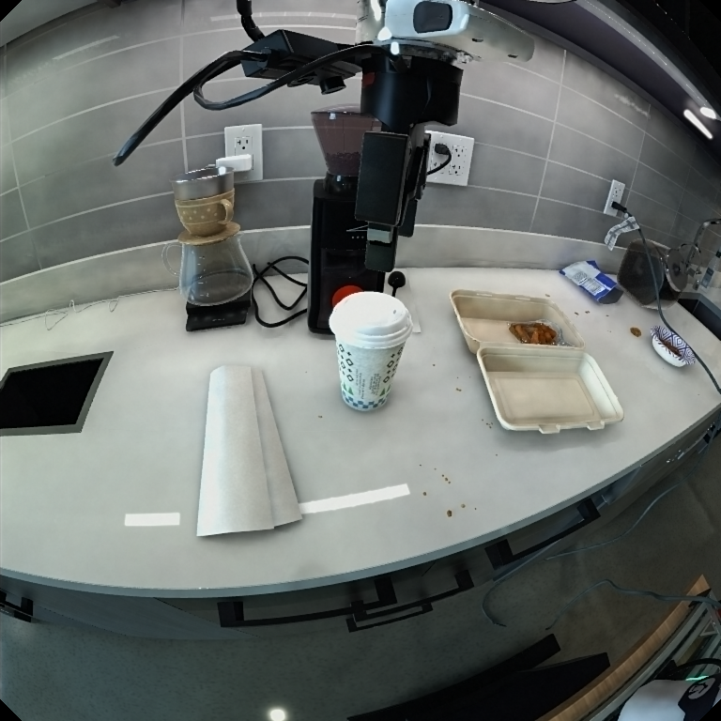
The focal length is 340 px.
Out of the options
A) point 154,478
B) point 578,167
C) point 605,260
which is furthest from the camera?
point 605,260

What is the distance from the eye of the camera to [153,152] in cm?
46.8

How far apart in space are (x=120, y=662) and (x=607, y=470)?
1.422m

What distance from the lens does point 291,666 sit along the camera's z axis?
2.380ft

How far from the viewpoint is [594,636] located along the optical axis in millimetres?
736

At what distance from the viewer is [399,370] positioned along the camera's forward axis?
0.492m

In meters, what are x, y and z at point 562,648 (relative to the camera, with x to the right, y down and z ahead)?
(0.703, 1.000, 0.731)

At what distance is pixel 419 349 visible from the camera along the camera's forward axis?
0.532 metres

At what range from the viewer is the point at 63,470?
0.990 ft

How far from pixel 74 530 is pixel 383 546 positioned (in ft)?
1.128

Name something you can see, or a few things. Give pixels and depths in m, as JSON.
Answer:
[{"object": "white folded paper", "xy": [241, 468], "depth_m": 0.330}, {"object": "black coffee grinder", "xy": [340, 213], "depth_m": 0.431}, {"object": "glass coffee carafe", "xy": [210, 275], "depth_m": 0.506}, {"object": "white plastic lid", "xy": [384, 312], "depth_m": 0.362}, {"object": "beige clamshell food container", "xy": [567, 382], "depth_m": 0.476}]

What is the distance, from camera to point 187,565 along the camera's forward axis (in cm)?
25.7

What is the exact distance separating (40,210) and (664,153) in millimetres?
1743

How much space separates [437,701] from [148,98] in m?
1.556

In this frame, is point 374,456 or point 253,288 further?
point 253,288

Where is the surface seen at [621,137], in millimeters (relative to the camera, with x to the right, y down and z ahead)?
(749, -638, 621)

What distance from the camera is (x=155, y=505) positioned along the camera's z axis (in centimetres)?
29.9

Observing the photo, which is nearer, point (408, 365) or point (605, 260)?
point (408, 365)
